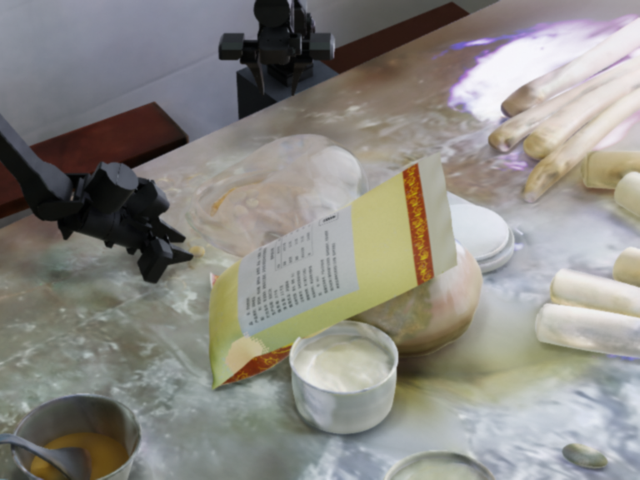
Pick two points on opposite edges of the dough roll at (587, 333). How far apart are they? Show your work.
True size ≈ 6.2 cm
Edges: (585, 350), (592, 309)
Size in pixels = sqrt((592 - 585)^2 + (350 - 309)^2) = 42 px
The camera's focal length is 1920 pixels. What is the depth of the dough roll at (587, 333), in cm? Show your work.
Distance from the camera = focal length * true size / size in pixels = 1920 * 6.2 / 42 = 283.4 cm
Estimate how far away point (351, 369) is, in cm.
277.9
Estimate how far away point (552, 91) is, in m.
3.381
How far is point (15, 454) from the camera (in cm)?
266.0
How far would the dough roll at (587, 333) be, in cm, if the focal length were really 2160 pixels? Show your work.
Distance from the camera = focal length * true size / size in pixels = 2160 * 6.2 / 42 = 318.9 cm
